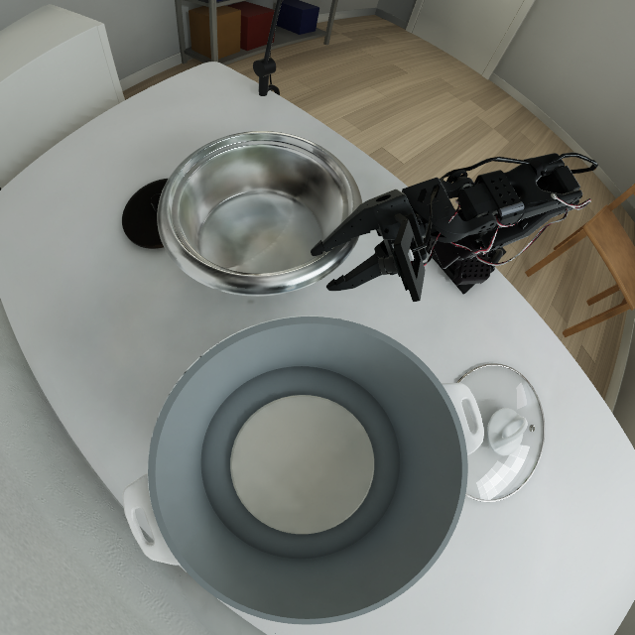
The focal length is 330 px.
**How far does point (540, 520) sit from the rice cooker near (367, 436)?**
35.7 cm.

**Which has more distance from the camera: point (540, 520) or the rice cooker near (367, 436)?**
Point (540, 520).

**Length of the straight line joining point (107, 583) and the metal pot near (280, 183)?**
49.3 cm.

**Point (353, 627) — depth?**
27.7 cm.

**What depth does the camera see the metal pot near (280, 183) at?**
42.9 cm.

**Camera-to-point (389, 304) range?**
42.3 cm.

